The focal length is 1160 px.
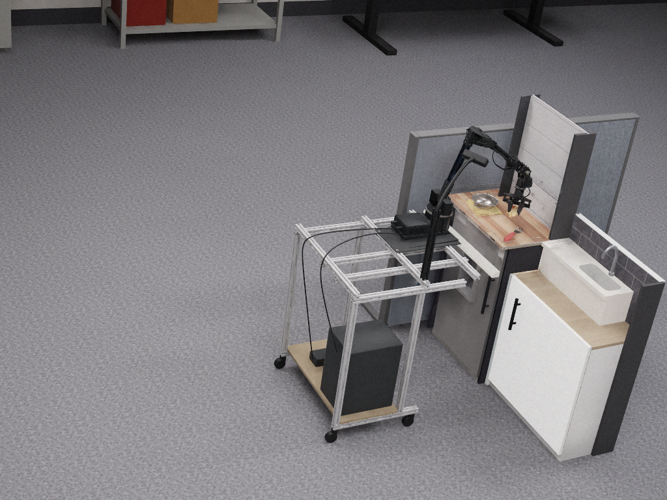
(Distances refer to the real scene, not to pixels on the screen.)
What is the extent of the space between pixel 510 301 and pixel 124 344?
56.02 inches

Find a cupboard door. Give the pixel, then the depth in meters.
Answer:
(549, 387), 3.974 meters

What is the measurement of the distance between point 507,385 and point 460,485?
0.522m

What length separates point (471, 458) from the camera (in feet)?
12.963

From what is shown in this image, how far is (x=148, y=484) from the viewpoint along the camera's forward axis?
364.1cm

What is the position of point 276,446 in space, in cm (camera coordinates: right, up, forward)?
(-19.1, -65.8, 387.9)

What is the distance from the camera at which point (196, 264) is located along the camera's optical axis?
190.06 inches

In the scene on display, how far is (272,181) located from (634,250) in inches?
68.50

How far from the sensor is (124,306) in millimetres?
4493

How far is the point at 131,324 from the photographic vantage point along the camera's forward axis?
439.2 centimetres

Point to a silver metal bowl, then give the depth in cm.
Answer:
(485,200), 429.2 cm

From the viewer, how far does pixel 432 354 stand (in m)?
4.465

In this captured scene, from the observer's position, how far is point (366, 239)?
5.191 m

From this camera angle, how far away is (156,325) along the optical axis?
4.404 m

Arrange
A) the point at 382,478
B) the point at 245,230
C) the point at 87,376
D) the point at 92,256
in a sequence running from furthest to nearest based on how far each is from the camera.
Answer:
the point at 245,230, the point at 92,256, the point at 87,376, the point at 382,478

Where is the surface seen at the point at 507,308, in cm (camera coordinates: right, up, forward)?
(62.4, -20.9, 414.5)

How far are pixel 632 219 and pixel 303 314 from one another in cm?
197.9

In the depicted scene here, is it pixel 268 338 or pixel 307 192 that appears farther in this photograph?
pixel 307 192

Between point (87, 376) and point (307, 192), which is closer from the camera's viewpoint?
point (87, 376)
